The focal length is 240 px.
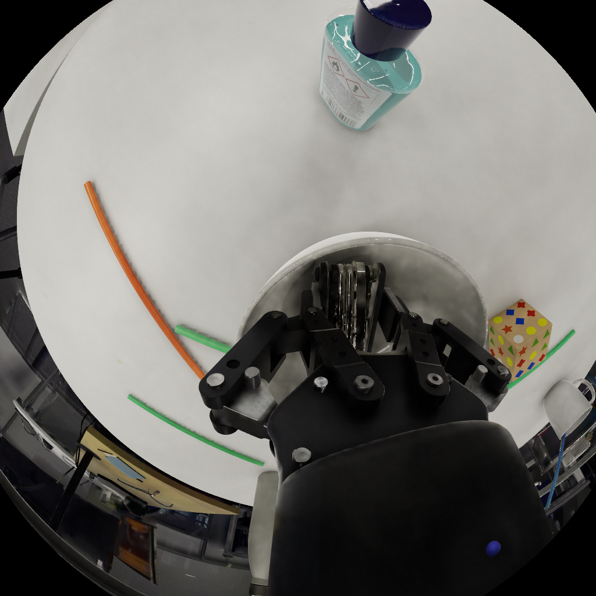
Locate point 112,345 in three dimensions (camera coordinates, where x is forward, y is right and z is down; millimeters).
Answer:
(247, -243, 62)

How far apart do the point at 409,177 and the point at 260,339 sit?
154mm

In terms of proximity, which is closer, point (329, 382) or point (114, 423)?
point (329, 382)

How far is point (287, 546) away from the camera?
30 mm

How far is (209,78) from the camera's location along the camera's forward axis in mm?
121

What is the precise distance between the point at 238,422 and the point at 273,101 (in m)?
0.193

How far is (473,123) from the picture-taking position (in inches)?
4.80

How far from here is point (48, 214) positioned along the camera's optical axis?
169 mm

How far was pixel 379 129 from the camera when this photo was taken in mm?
137

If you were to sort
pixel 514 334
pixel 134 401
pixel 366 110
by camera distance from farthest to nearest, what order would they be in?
pixel 134 401 → pixel 514 334 → pixel 366 110

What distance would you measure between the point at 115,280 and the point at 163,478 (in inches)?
27.74

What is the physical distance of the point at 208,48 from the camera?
0.107 metres

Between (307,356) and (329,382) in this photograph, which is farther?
(307,356)

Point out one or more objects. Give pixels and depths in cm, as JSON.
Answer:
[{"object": "green straw", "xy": [202, 340], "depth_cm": 21.9}, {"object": "orange straw", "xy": [114, 247], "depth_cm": 17.9}, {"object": "white mug", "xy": [552, 394], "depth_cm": 24.6}, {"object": "puzzle cube", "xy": [517, 341], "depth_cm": 15.7}]

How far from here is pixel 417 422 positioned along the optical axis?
0.213 feet

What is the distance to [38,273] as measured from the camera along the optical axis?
0.206 m

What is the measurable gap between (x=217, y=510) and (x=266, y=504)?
23.61 inches

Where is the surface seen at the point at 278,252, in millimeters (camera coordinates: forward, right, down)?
(185, -15, -35)
